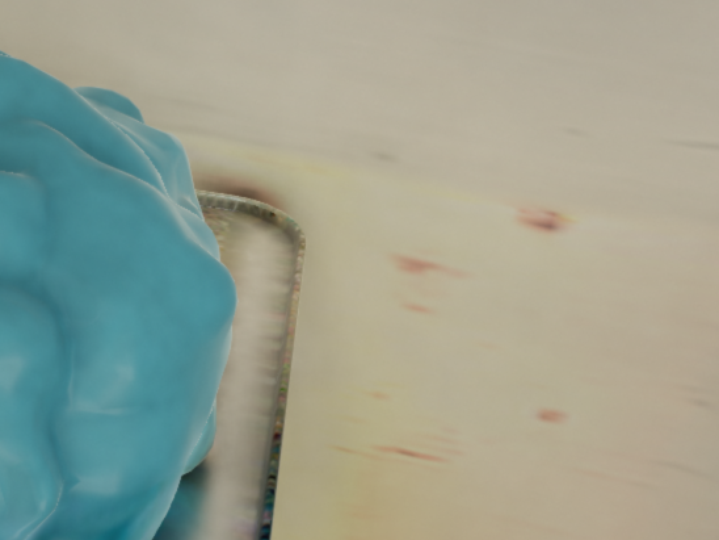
The spot at (118, 87) and the spot at (113, 20): distance in m? Number only.
0.022
Who is nearer to the camera, the spot at (113, 360) or the spot at (617, 482)?
spot at (113, 360)
For this image, is the spot at (113, 20) less than 0.8 m away from the camera? Write 1 for yes and 0 for no.
1
how far is the spot at (617, 482) from the spot at (336, 333) in real life
[m] Number only.
0.101
What's the distance from my viewpoint to the spot at (118, 87) in m? Number only.
0.444
Depth of the spot at (38, 28) from the viewer in m? Number only.
0.439
